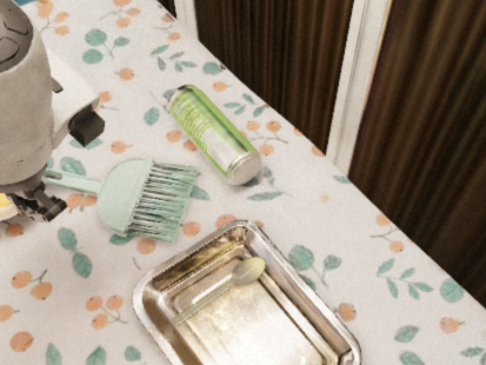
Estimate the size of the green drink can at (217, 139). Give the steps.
Actual span: about 15.8 cm
Endpoints: (174, 91), (252, 177)
Span in the image = sqrt((252 - 174)^2 + (177 - 91)^2) = 116 px
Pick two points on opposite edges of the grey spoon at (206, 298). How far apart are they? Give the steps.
Actual span: about 13.0 cm
Endpoints: (173, 321), (264, 260)
Span in the image = sqrt((264 - 173)^2 + (321 - 260)^2) = 110 px
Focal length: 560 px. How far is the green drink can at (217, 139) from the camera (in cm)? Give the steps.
Distance from the camera = focal length * actual span / span in the image = 560 * 15.8 / 116 = 76.3 cm
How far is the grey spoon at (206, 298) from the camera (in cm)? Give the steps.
Distance from the camera = focal length * actual span / span in the image = 560 * 13.0 / 110 = 66.2 cm
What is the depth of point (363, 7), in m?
0.658
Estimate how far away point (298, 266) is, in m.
0.710
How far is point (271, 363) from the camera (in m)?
0.645
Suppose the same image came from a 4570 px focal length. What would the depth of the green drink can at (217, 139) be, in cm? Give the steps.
Distance from the camera = focal length * actual span / span in the image = 4570 * 15.8 / 116 = 622.5 cm
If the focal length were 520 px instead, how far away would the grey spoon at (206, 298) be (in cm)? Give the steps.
Distance from the camera = focal length * actual span / span in the image = 520 * 13.0 / 110 = 61.5 cm
